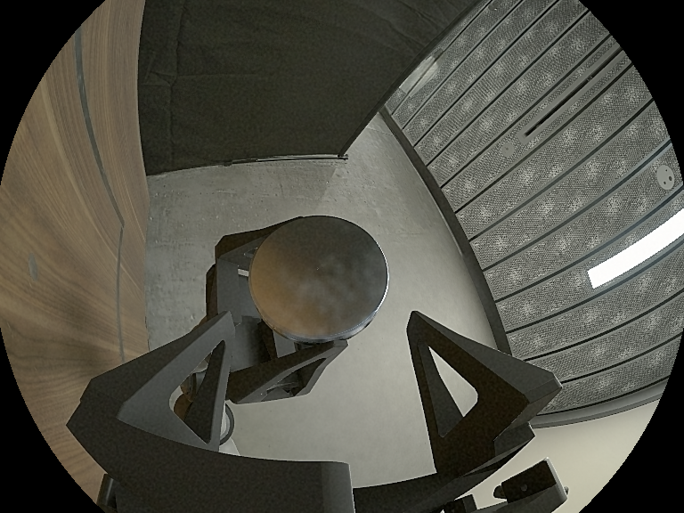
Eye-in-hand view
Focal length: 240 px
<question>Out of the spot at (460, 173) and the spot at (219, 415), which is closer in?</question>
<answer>the spot at (219, 415)</answer>
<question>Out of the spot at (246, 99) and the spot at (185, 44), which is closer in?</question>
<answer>the spot at (185, 44)</answer>
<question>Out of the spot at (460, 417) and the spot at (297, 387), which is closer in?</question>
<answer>the spot at (460, 417)</answer>
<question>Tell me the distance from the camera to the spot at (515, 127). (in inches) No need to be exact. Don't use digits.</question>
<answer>thirty-seven inches</answer>
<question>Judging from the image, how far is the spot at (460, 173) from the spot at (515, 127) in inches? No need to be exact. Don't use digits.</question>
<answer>eighteen inches</answer>
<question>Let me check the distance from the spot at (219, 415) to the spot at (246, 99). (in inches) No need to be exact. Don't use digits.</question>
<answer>thirty-two inches</answer>
